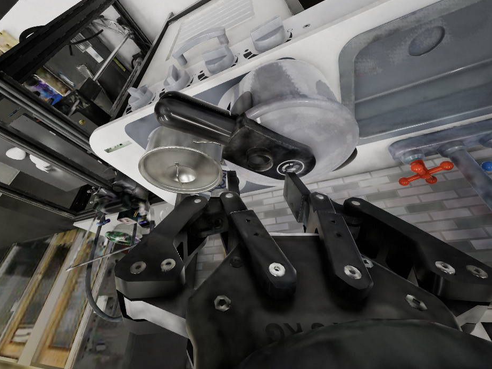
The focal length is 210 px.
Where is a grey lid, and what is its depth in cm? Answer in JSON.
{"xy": [278, 125], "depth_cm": 17.5}
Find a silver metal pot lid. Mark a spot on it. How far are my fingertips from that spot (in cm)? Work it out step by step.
Where the fingertips would meet: pixel (259, 182), depth: about 17.0 cm
Silver metal pot lid: pixel (206, 175), depth: about 30.8 cm
Ahead = object depth - fingertip depth = 30.8 - 17.0 = 13.8 cm
Right of the fingertips: about -5.5 cm
Down from the fingertips: about 0.9 cm
Total distance = sqrt(ahead^2 + right^2 + down^2) = sqrt(13.8^2 + (-5.5)^2 + 0.9^2) = 14.9 cm
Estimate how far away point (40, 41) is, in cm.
37.3
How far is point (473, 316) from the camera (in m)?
0.074
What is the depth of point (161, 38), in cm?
53.7
